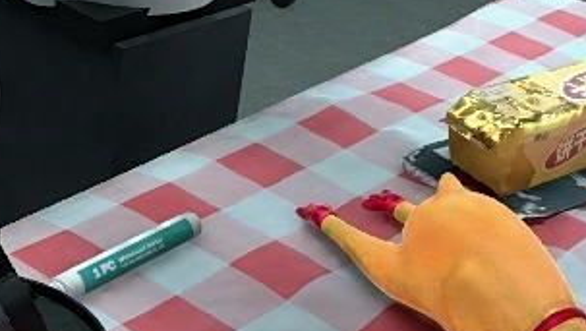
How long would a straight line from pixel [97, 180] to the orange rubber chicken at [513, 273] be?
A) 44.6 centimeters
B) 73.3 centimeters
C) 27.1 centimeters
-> A)
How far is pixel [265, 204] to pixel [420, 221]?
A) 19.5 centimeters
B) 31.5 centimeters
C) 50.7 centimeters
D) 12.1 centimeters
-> D)
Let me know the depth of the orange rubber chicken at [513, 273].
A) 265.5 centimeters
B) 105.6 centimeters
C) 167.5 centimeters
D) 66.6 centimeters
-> D)
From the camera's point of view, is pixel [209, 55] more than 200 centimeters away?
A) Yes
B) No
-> B)
